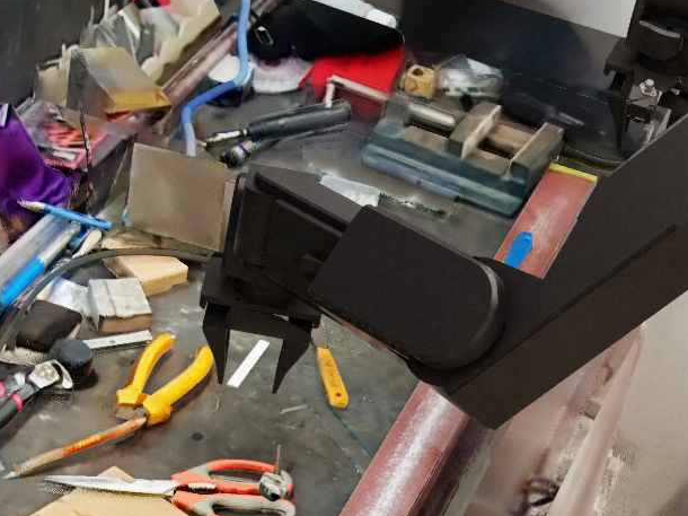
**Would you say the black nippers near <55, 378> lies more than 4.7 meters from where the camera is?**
No

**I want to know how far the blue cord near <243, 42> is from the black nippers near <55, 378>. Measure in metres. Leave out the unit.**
0.63

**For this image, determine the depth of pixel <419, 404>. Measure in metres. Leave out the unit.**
2.02

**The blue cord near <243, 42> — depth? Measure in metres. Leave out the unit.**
2.49

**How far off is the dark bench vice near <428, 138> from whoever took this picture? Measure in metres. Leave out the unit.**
2.42

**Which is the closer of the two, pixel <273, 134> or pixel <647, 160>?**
pixel <647, 160>

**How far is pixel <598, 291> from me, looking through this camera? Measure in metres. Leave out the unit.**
1.55

